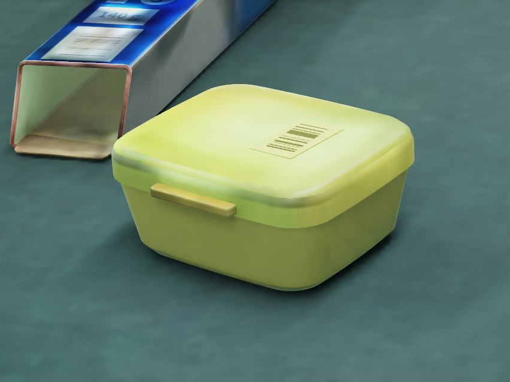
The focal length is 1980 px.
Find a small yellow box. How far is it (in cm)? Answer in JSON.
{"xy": [225, 151], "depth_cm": 69.8}
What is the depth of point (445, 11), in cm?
94.6
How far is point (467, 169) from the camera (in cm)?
78.3
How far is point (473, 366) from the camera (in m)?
0.645
